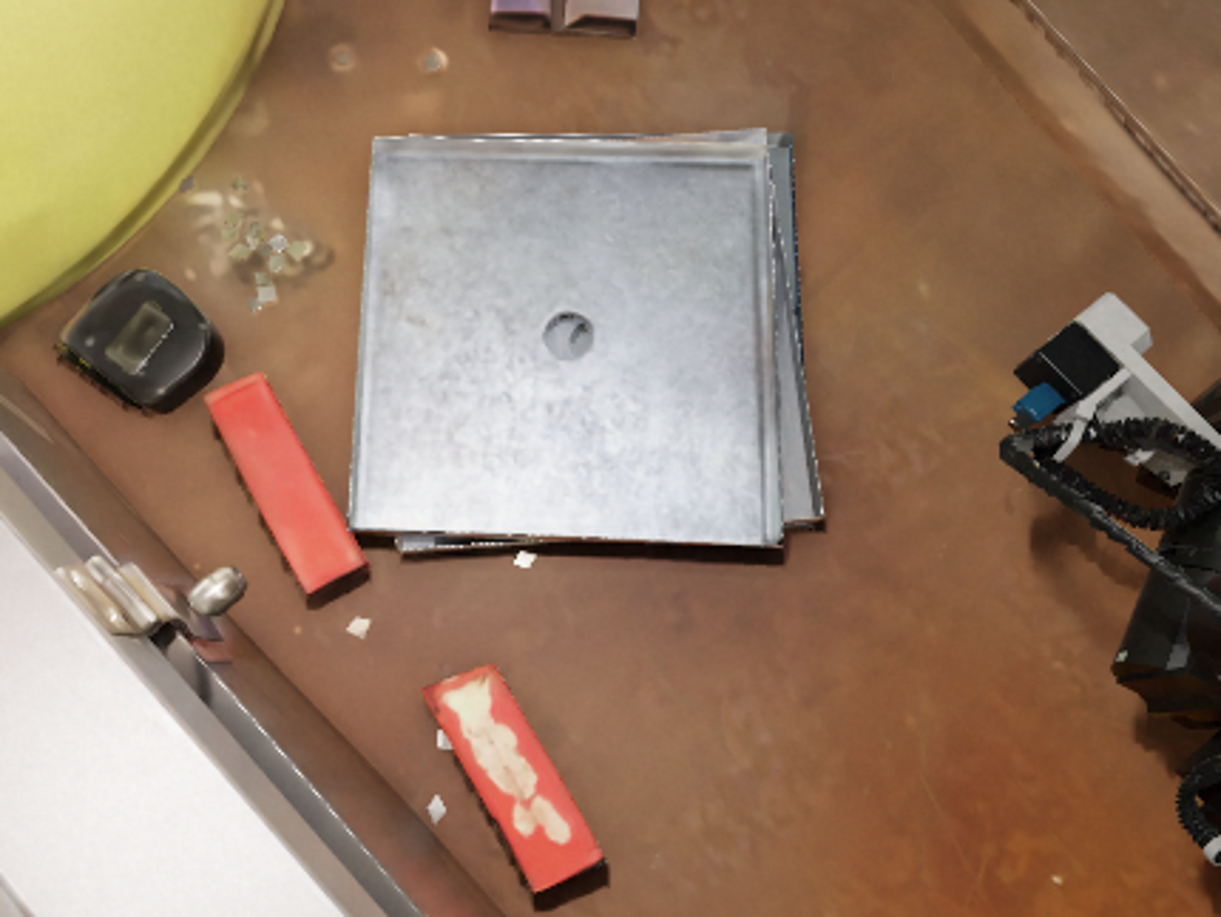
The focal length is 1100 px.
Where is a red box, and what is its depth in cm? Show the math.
Location: (521, 784)
Edges: (458, 676), (571, 877)
Size in pixels = √((571 - 458)² + (877 - 676)²) = 231 px
Physical size ≈ 11.6 cm
Distance = focal length · physical size / size in pixels = 1100 · 11.6 / 231 = 55.2 cm
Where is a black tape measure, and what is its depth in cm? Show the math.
Location: (180, 347)
Edges: (90, 297), (200, 391)
Size in pixels = √((200 - 90)² + (391 - 297)²) = 145 px
Physical size ≈ 8.3 cm
Distance = focal length · physical size / size in pixels = 1100 · 8.3 / 145 = 63.0 cm
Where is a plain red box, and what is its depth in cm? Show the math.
Location: (268, 481)
Edges: (228, 383), (340, 584)
Size in pixels = √((340 - 228)² + (584 - 383)²) = 230 px
Physical size ≈ 13.0 cm
Distance = focal length · physical size / size in pixels = 1100 · 13.0 / 230 = 62.2 cm
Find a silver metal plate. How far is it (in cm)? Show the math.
Location: (515, 415)
Edges: (358, 333), (777, 345)
Size in pixels = √((777 - 358)² + (345 - 333)²) = 419 px
Physical size ≈ 23.7 cm
Distance = focal length · physical size / size in pixels = 1100 · 23.7 / 419 = 62.2 cm
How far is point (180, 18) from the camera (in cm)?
59.4
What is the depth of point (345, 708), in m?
0.617
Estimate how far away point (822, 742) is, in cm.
60.5
